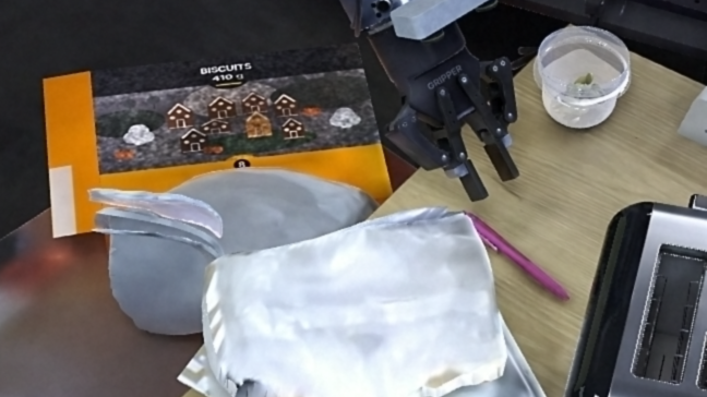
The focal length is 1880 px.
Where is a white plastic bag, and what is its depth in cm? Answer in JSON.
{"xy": [352, 304], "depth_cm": 154.8}
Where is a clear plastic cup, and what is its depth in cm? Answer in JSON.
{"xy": [555, 58], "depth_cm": 181.8}
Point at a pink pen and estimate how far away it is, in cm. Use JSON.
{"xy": [541, 276], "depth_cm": 167.7}
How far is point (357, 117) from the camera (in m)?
2.033
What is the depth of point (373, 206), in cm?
192.1
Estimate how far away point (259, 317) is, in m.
1.532
